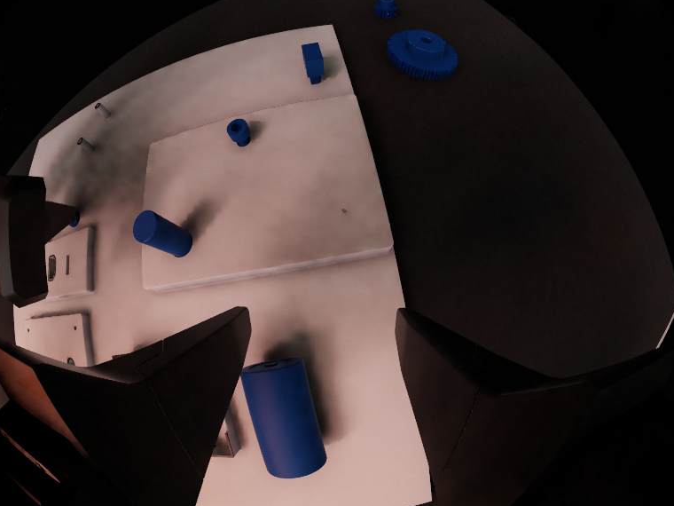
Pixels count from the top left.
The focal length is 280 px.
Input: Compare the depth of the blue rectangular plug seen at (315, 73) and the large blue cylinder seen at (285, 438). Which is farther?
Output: the blue rectangular plug
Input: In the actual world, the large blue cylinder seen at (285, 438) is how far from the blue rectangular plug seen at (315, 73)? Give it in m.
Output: 0.219 m
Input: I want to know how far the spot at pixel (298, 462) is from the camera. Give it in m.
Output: 0.106 m
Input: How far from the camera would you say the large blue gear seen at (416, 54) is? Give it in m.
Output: 0.183 m
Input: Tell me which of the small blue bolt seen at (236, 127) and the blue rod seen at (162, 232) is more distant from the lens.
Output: the small blue bolt
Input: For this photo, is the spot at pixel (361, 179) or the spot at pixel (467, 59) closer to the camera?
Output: the spot at pixel (361, 179)
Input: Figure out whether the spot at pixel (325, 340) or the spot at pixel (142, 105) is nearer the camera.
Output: the spot at pixel (325, 340)
